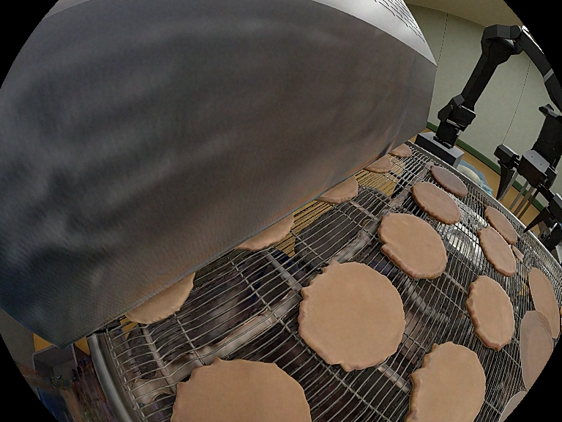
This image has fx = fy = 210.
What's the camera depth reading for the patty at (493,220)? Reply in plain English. The z-distance from the camera to the patty at (493,220) is 23.4 cm.
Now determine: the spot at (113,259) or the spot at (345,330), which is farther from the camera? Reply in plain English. Comparing the spot at (345,330) and the spot at (113,259), the more distant object is the spot at (345,330).
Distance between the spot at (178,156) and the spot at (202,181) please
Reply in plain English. The distance from the spot at (178,156) to the spot at (202,181) is 2.1 cm.
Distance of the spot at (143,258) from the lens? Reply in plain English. The estimated depth of the spot at (143,258) from the camera is 10.4 cm.
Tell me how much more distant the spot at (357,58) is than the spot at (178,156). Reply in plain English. The depth offset of the spot at (357,58) relative to the spot at (178,156) is 4.0 cm.
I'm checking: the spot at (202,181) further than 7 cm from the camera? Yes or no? yes
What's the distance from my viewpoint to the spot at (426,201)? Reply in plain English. The image puts the spot at (426,201) at a depth of 24.9 cm.
